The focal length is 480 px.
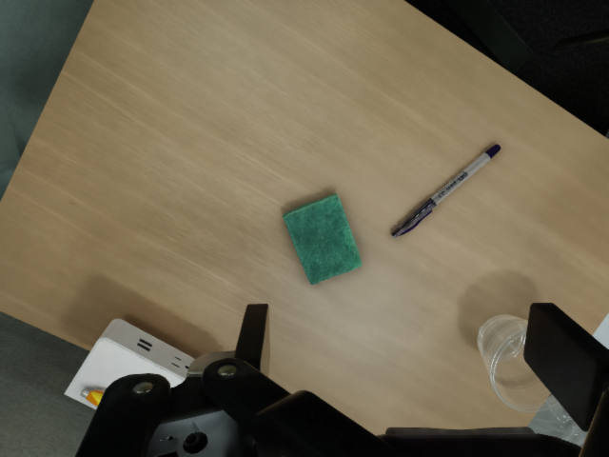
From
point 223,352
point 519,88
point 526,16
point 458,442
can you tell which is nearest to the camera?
point 458,442

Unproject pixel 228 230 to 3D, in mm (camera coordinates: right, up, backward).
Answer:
(-80, -3, -501)

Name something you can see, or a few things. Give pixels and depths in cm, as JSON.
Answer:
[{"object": "clear plastic cup", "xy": [491, 331], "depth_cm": 51.9}, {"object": "green sponge", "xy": [324, 248], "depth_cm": 49.6}, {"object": "gel pen", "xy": [490, 155], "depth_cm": 49.7}]

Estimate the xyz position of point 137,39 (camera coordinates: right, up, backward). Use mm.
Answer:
(-159, 180, -452)

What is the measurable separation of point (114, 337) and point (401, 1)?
42.1 centimetres

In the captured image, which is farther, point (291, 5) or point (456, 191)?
point (456, 191)

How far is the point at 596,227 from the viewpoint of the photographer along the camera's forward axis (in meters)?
0.537

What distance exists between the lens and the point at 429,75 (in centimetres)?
48.4

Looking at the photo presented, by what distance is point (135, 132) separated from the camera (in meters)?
0.471

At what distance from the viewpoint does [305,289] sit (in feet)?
1.718

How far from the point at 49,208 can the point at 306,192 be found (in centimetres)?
26.1

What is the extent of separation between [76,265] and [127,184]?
102 mm

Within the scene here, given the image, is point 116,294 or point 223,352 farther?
point 116,294

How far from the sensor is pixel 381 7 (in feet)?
1.526

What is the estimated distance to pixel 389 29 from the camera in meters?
0.470

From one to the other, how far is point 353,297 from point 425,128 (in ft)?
0.651

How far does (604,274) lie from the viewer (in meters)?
0.552

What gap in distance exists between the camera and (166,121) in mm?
471
